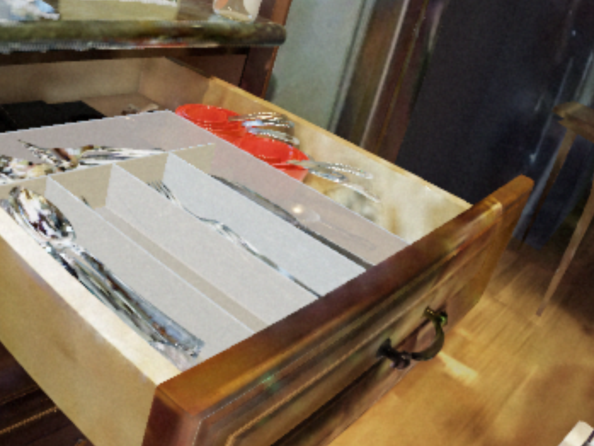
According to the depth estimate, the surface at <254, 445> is 12.6 in from the camera.
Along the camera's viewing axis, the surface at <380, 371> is 18.1 in out.
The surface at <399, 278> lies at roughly 14.3 in from the camera.
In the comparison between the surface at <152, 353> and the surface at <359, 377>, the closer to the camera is the surface at <152, 353>.
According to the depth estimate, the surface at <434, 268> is 16.3 in from the camera.
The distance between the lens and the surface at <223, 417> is 9.6 in.
